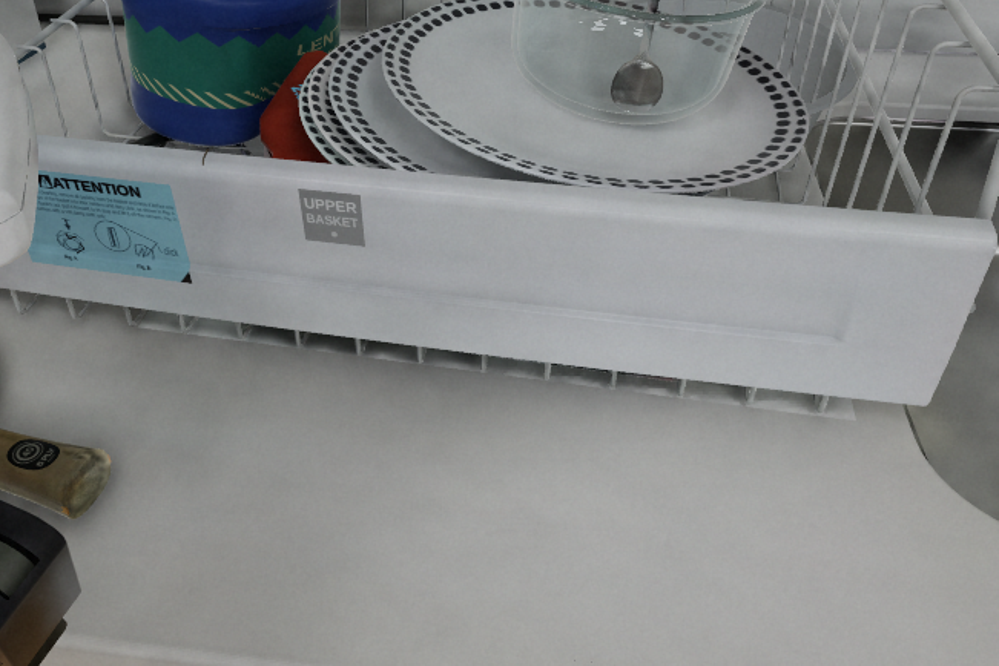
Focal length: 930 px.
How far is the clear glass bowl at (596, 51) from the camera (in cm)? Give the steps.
Physical span ~ 13.3 cm
Edges: (514, 9), (742, 41)
Span in the image = sqrt((742 - 514)**2 + (41 - 9)**2) = 230 px
Depth = focal length * physical span / span in the image = 930 * 13.3 / 230 = 53.8 cm
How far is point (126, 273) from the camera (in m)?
0.498
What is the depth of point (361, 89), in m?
0.593
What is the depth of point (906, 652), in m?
0.381
